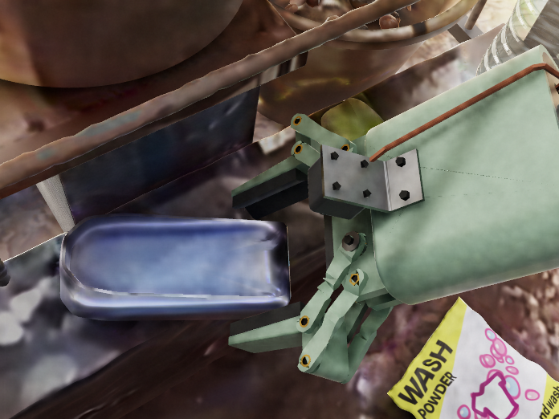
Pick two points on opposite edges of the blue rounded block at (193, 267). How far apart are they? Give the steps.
Real size: about 12.7 cm
Edges: (59, 267), (289, 267)
Size in pixels = 289 - 59 = 230 px
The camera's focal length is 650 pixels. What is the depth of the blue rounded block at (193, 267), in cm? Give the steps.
Distance = focal length * real size / size in pixels = 650 * 12.7 / 230 = 35.9 cm
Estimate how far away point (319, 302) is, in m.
0.32
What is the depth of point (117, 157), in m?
0.39
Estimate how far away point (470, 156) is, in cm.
28.7
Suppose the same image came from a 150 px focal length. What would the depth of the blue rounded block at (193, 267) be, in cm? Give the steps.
Distance = focal length * real size / size in pixels = 150 * 12.7 / 230 = 8.3 cm
